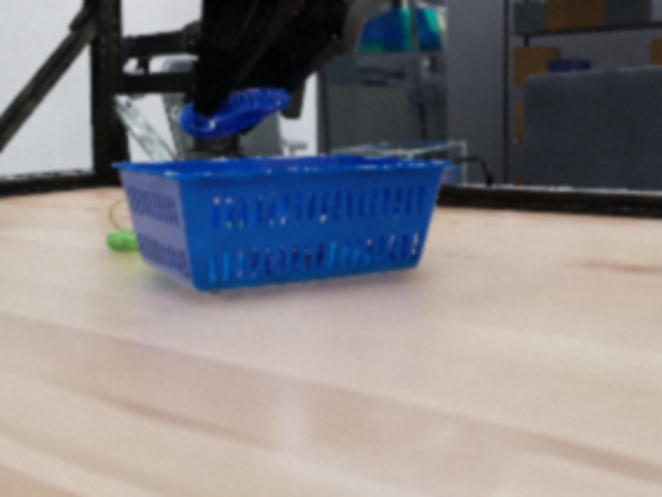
Tell me the distance from the camera to the blue bin at column 185, row 232. Give it in mm. Number only. -> 360
From this vantage point, how far off is the blue ring at column 255, row 106 (mm)? Number only. -> 397
Give the depth of the point at column 388, row 323 relative to the camera. Give it in mm. Number only. -> 336
